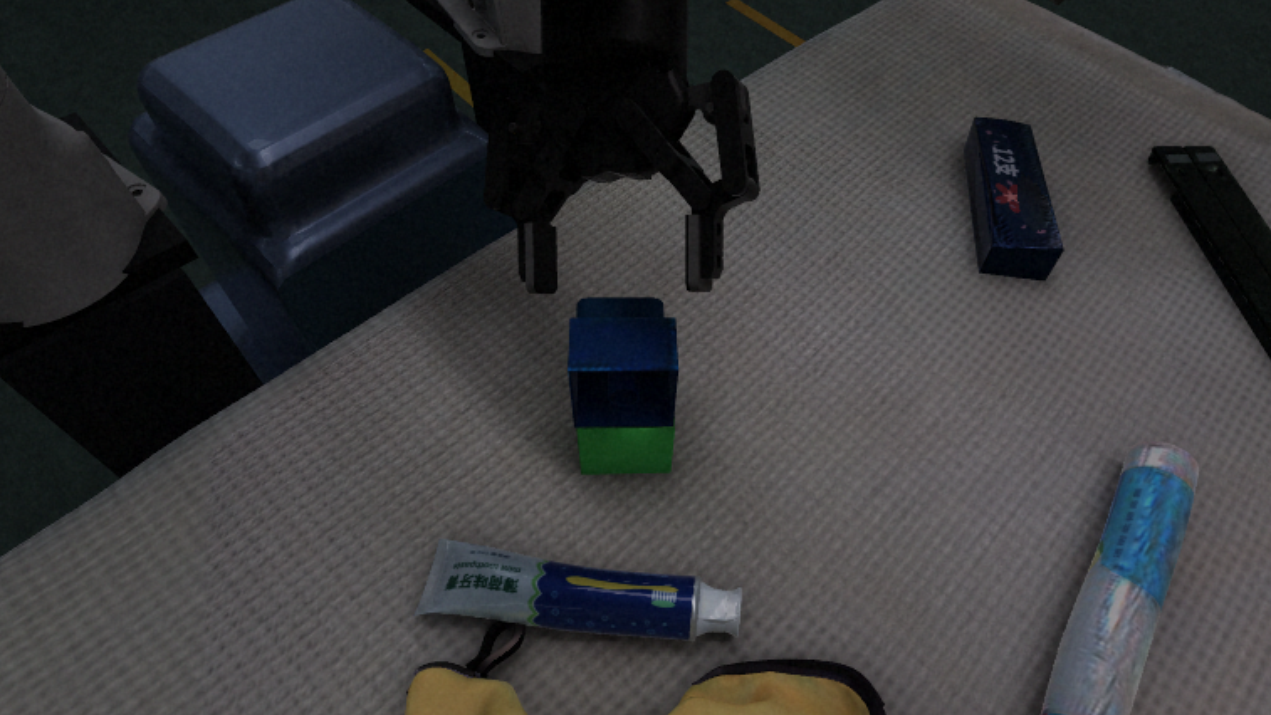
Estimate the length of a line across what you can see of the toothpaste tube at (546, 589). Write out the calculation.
Real size ≈ 19.5 cm
Edge pixels: (428, 577), (740, 609)
Apparent size = sqrt((740 - 428)^2 + (609 - 577)^2) = 314 px
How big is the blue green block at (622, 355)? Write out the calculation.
Real size ≈ 8.2 cm
Edge pixels: (622, 297), (622, 425)
Apparent size = 425 - 297 = 128 px
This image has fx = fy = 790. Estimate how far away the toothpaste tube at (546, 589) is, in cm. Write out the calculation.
Depth = focal length * real size / apparent size = 790 * 19.5 / 314 = 49.1 cm
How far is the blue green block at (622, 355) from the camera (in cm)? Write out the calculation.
Depth = focal length * real size / apparent size = 790 * 8.2 / 128 = 50.6 cm
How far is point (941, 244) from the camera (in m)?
0.69
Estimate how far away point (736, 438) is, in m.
0.57
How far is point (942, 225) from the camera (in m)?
0.71
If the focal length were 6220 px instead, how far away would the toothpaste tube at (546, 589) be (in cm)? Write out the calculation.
Depth = focal length * real size / apparent size = 6220 * 19.5 / 314 = 386.3 cm
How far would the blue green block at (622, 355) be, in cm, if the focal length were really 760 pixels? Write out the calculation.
Depth = focal length * real size / apparent size = 760 * 8.2 / 128 = 48.7 cm
